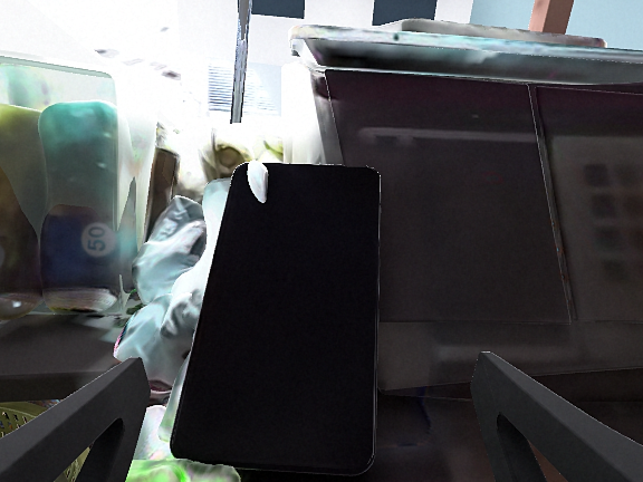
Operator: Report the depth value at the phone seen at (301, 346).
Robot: 161 mm
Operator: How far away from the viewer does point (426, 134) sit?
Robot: 210 mm
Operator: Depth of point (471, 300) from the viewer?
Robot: 188 mm
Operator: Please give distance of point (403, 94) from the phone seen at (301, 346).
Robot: 147 mm
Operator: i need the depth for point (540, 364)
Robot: 184 mm
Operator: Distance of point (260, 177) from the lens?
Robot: 184 mm
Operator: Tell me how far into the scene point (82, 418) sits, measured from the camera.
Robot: 76 mm
